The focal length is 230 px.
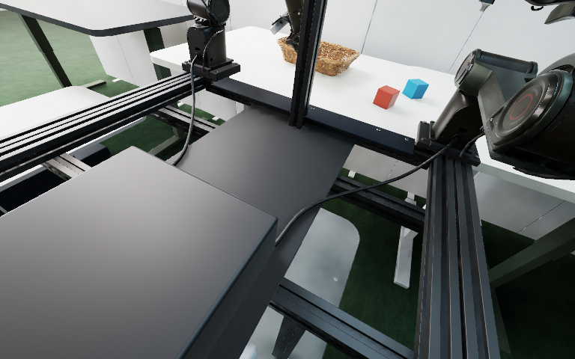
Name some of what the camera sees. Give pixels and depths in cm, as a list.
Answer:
- basket (339, 65): 79.7 cm
- blue cube (416, 90): 75.3 cm
- cable (342, 194): 37.3 cm
- red cube (388, 99): 67.7 cm

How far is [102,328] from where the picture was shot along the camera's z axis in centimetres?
16.4

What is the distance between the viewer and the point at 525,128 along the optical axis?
177mm

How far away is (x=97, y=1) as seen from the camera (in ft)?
4.17

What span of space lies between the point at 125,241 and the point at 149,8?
159.7 cm

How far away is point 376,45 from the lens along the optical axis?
3.637ft

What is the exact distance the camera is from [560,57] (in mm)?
875

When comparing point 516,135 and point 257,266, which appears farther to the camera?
point 257,266

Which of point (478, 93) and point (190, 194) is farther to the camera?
point (478, 93)

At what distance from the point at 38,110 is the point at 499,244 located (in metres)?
2.40

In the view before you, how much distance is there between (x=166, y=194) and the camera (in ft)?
0.84

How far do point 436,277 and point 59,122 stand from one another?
2.070 feet

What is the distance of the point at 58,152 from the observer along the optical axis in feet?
1.25

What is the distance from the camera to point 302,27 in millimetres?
383

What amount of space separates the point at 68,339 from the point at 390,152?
0.52 m

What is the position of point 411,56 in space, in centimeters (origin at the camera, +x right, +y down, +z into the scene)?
(58.5, -58.2, 107.4)

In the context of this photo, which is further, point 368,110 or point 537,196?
point 537,196

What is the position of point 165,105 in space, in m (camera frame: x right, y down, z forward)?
(-0.284, -0.172, 0.531)
